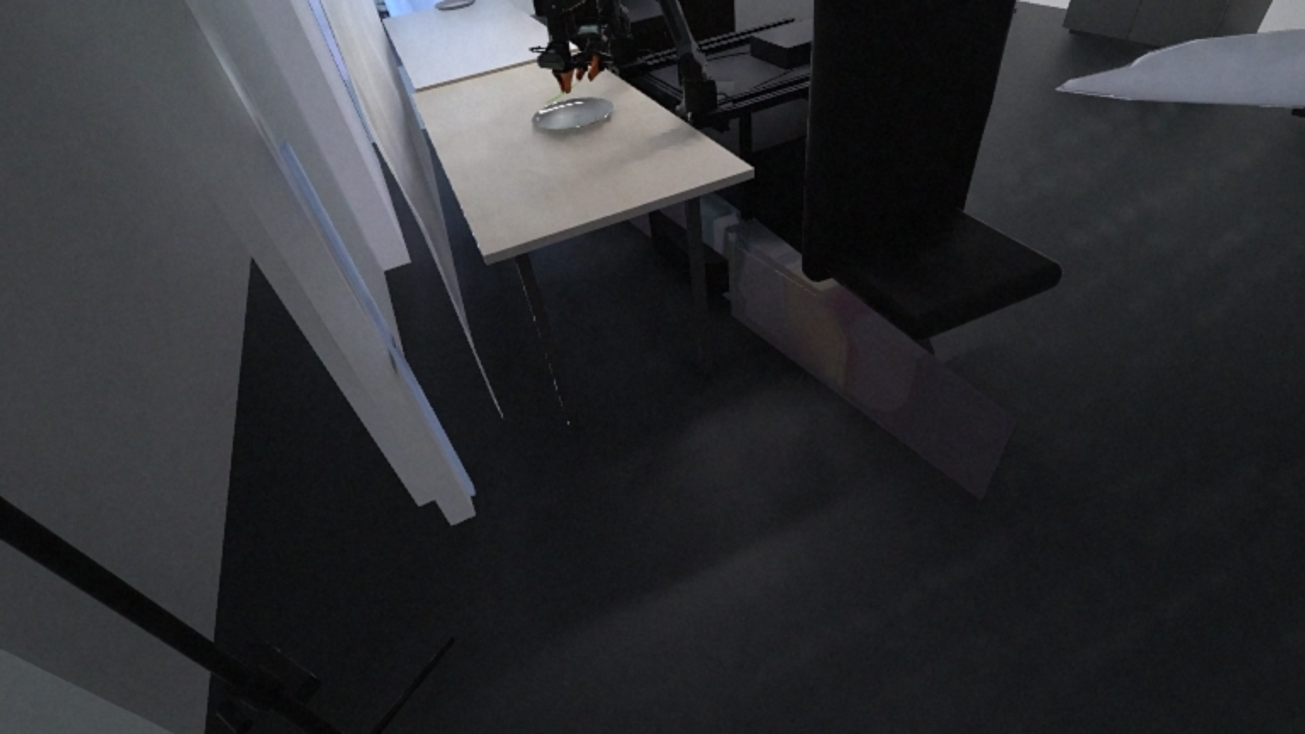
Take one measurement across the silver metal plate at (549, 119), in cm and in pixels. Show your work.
Real span ≈ 26.5 cm
Edge pixels: (532, 119), (613, 109)
Span in pixels = sqrt((613 - 532)^2 + (119 - 109)^2) = 82 px
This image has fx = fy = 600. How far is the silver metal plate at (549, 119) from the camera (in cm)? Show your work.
Depth = focal length * real span / span in pixels = 600 * 26.5 / 82 = 193.9 cm
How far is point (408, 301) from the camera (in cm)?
263.2
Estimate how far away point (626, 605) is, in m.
1.494
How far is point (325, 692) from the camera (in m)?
1.427
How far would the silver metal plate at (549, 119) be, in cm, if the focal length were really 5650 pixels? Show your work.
Depth = focal length * real span / span in pixels = 5650 * 26.5 / 82 = 1825.9 cm
